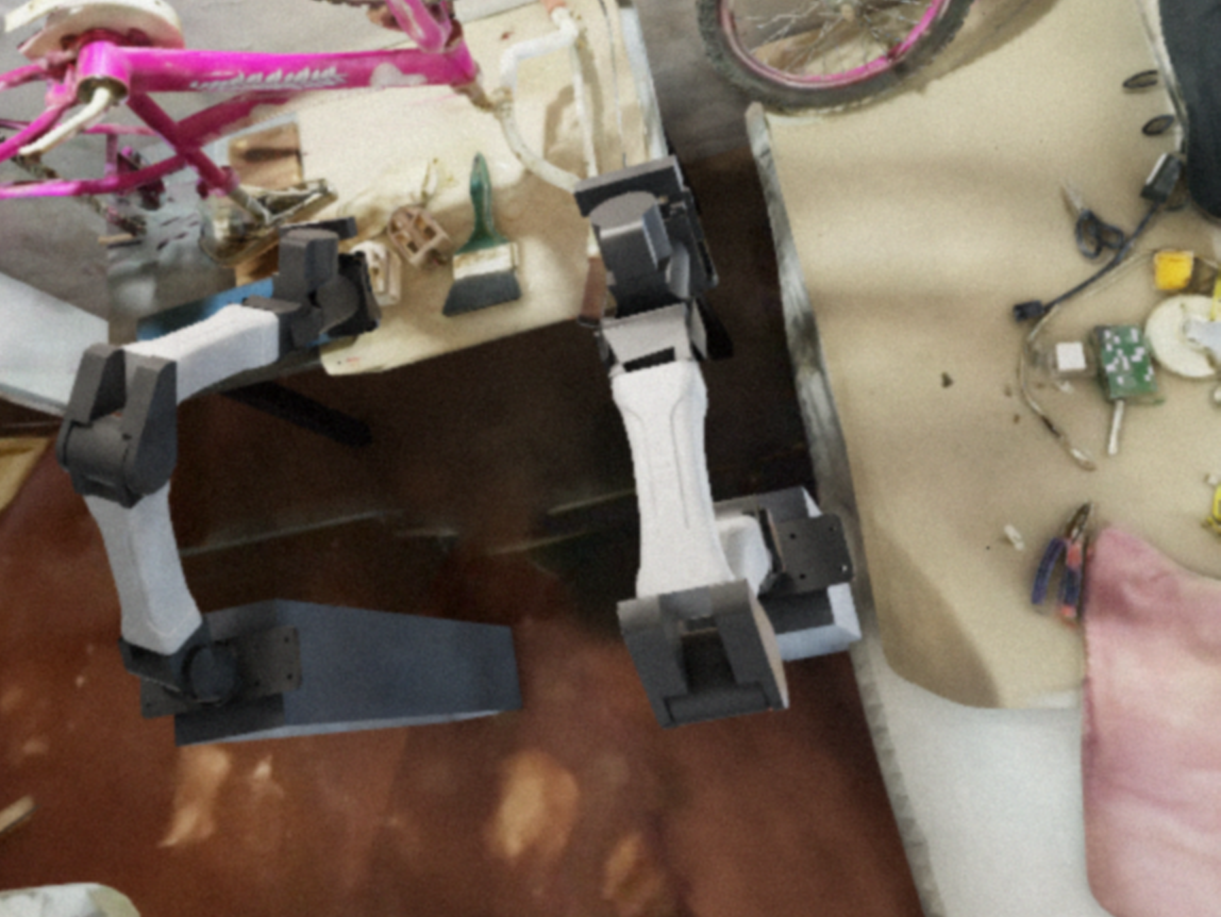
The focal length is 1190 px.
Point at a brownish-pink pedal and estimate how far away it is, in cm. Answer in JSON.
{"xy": [405, 228], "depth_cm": 159.2}
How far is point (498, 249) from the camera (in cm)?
156.0
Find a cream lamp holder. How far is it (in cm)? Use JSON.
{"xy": [1196, 364], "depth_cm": 153.5}
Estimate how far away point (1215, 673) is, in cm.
138.0
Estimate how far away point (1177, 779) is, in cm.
137.2
